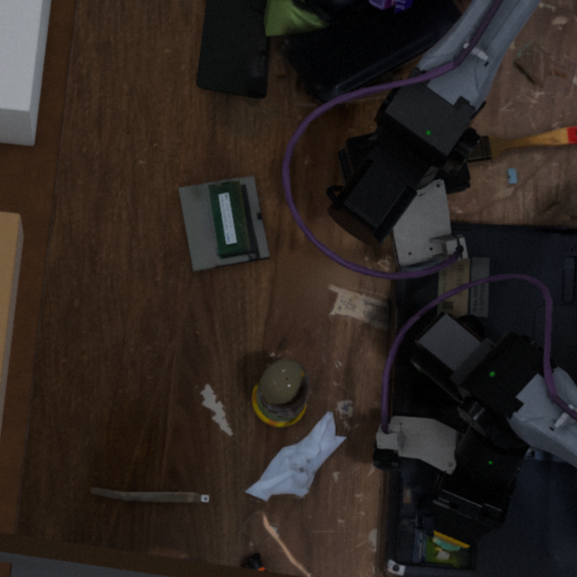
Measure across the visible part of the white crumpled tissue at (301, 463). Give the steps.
Real size ≈ 3.8 cm
Opposite edges: (283, 447), (314, 474)
Size in pixels = sqrt((314 - 283)^2 + (474 - 447)^2) = 41 px
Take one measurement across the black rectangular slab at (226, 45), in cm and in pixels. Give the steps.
Real size ≈ 6.5 cm
Opposite edges: (201, 43), (269, 51)
Size in pixels = sqrt((269 - 201)^2 + (51 - 43)^2) = 68 px
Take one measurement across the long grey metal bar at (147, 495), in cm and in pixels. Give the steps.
Real size ≈ 11.1 cm
Opposite edges: (90, 493), (208, 499)
Size in pixels = sqrt((208 - 90)^2 + (499 - 493)^2) = 118 px
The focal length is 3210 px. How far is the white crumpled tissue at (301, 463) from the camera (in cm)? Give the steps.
Depth = focal length * real size / size in pixels = 3210 * 3.8 / 41 = 297.5 cm
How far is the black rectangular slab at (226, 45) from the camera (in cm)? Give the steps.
Depth = focal length * real size / size in pixels = 3210 * 6.5 / 68 = 306.8 cm
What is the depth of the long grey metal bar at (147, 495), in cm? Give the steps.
Depth = focal length * real size / size in pixels = 3210 * 11.1 / 118 = 302.0 cm
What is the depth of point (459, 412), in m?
2.782
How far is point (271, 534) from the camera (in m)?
3.003
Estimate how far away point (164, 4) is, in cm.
308.0
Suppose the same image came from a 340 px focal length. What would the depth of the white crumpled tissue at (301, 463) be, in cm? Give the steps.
Depth = focal length * real size / size in pixels = 340 * 3.8 / 41 = 31.5 cm
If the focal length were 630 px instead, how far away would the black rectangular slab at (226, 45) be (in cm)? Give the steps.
Depth = focal length * real size / size in pixels = 630 * 6.5 / 68 = 60.2 cm
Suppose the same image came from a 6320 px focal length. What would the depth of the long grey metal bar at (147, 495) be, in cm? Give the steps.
Depth = focal length * real size / size in pixels = 6320 * 11.1 / 118 = 594.5 cm
